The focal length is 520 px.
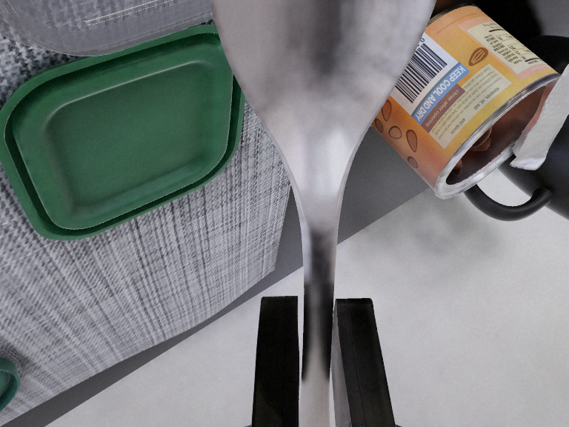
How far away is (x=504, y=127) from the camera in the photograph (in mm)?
314

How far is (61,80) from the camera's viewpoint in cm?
15.4

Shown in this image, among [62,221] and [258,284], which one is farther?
[258,284]

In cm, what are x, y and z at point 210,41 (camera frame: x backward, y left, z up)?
(-17.6, 2.5, 5.7)

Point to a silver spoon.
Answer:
(328,81)

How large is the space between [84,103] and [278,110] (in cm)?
10.0

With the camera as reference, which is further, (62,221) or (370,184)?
(370,184)

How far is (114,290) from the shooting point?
282 millimetres

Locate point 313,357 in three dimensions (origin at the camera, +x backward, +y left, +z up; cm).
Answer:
(-10.4, -0.6, -2.9)

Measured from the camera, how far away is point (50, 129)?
0.17m

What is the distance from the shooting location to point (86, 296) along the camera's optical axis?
26.9 cm

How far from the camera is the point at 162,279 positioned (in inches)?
11.98

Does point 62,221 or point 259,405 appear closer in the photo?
point 259,405

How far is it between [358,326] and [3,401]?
0.27 metres

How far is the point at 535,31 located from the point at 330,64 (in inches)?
13.07

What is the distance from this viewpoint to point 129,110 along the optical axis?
18.0cm

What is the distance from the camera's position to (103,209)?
0.21 meters

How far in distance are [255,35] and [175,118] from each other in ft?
0.40
